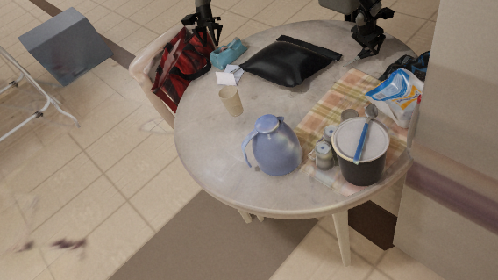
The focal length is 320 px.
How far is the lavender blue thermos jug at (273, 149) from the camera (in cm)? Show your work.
True size ≈ 16.9 cm
Endpoints: (246, 162), (297, 138)
Apparent size = √((297 - 246)² + (162 - 138)²) = 56 px
Distance from the camera = focal length × true size / apparent size = 320 × 16.9 / 56 = 96.6 cm
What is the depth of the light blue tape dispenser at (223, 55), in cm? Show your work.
True size ≈ 15.6 cm
Endpoints: (212, 64), (241, 43)
Apparent size = √((241 - 212)² + (64 - 43)²) = 36 px
Distance from the camera = focal length × true size / apparent size = 320 × 15.6 / 36 = 138.7 cm
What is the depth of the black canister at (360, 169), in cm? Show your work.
True size ≈ 11.9 cm
Endpoints: (340, 170), (384, 168)
Apparent size = √((384 - 340)² + (170 - 168)²) = 44 px
Distance from the camera = focal length × true size / apparent size = 320 × 11.9 / 44 = 86.5 cm
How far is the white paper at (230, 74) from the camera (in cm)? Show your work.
True size ≈ 10.4 cm
Endpoints: (215, 74), (241, 75)
Apparent size = √((241 - 215)² + (75 - 74)²) = 26 px
Distance from the camera = focal length × true size / apparent size = 320 × 10.4 / 26 = 128.0 cm
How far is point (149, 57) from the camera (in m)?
1.448
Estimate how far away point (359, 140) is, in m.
0.830
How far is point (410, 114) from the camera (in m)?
0.948
